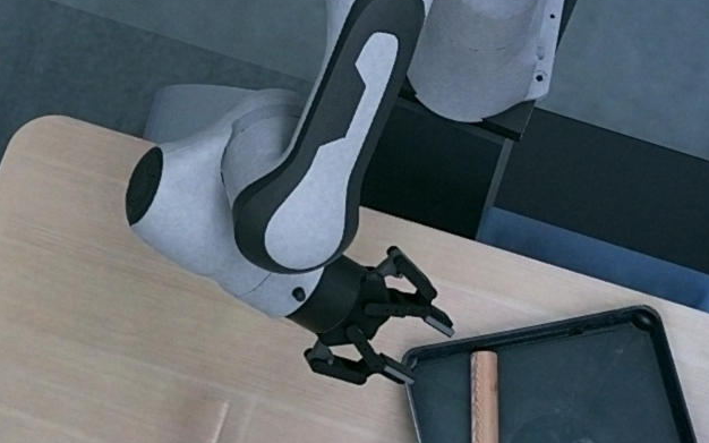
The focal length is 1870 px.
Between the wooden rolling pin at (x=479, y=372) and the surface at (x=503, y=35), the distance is 35 centimeters.
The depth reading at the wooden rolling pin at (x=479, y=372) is 194 centimeters.
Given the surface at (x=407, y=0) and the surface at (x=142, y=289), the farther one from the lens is the surface at (x=142, y=289).
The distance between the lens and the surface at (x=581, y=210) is 277 centimeters.
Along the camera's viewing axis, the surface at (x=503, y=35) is 191 centimeters out.
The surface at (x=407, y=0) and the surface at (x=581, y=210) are 139 centimeters apart.
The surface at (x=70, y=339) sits 197 centimeters from the camera.
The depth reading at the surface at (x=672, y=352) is 200 centimeters.
